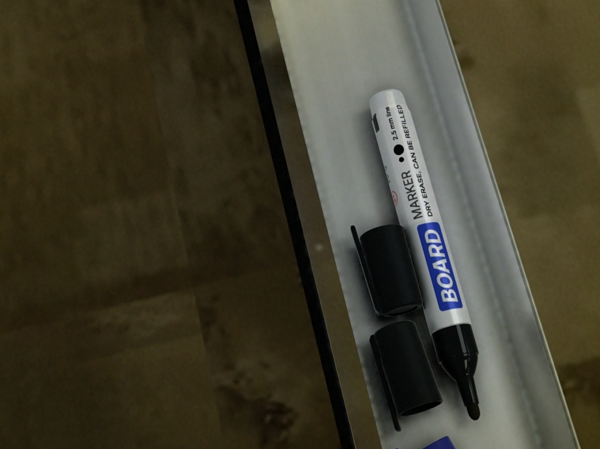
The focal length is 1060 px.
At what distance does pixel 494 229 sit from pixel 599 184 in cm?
92.6

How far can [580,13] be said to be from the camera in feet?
4.417

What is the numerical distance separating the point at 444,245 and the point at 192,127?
3.213 feet

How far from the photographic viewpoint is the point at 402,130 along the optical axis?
0.398 meters

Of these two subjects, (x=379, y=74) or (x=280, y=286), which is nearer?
(x=379, y=74)

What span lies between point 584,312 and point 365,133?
34.13 inches

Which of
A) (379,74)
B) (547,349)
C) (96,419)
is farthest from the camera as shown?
(96,419)

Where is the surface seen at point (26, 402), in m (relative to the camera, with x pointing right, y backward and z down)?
(-0.318, -1.234, 0.208)

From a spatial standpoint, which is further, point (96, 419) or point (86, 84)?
point (86, 84)

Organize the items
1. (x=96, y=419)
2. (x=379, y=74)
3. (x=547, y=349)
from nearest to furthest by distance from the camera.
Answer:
(x=547, y=349), (x=379, y=74), (x=96, y=419)

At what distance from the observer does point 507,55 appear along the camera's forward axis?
1.335 metres

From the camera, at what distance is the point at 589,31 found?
1337 millimetres

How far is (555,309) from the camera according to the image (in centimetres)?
122.0

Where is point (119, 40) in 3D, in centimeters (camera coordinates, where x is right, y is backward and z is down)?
(-23.7, -138.8, -24.2)

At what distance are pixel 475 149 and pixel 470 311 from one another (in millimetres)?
60

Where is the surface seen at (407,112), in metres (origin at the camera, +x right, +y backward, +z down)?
(0.041, -0.403, -0.043)

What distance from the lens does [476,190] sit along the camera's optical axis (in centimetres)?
39.7

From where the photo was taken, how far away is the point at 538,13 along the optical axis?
1351 mm

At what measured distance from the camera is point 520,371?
38.0 cm

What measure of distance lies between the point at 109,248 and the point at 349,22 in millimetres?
901

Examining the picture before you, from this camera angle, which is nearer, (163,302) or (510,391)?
(510,391)

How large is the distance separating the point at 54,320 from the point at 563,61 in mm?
700

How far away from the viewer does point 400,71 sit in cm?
42.5
